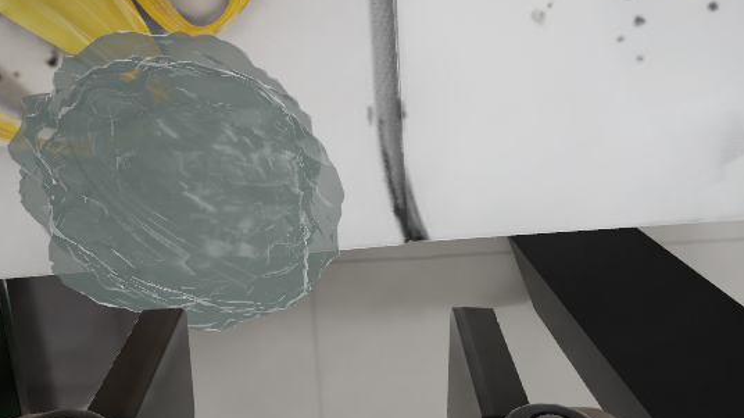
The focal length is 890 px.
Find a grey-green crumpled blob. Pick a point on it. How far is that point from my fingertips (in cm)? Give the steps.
Where the fingertips would meet: pixel (320, 357), depth ~ 15.2 cm
Grey-green crumpled blob: pixel (193, 143), depth ~ 32.7 cm
Forward = object depth - fingertip depth = 32.7 - 15.2 = 17.5 cm
Right of the fingertips ~ -5.3 cm
Down from the fingertips ~ -7.0 cm
Distance = sqrt(forward**2 + right**2 + down**2) = sqrt(17.5**2 + (-5.3)**2 + (-7.0)**2) = 19.6 cm
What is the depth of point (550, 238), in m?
1.16
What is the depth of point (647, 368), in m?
0.77
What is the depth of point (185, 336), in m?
0.15
